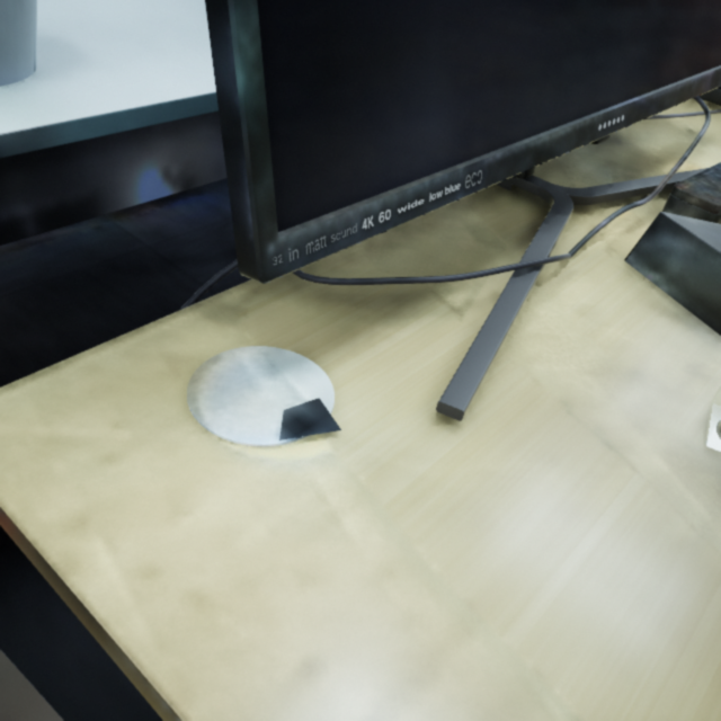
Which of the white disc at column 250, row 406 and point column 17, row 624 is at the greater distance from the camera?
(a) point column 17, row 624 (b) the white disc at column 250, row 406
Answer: (a) point column 17, row 624
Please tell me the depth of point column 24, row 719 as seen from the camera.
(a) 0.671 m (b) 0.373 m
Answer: (a) 0.671 m
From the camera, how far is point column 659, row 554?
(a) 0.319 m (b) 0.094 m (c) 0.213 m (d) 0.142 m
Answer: (a) 0.319 m
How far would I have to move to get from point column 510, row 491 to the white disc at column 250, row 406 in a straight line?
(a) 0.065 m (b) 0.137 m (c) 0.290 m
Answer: (b) 0.137 m
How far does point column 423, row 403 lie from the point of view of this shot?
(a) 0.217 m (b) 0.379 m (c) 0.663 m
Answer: (b) 0.379 m
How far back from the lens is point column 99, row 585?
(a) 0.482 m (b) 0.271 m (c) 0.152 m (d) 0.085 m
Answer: (b) 0.271 m
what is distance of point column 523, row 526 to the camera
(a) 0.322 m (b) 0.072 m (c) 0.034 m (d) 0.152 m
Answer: (a) 0.322 m
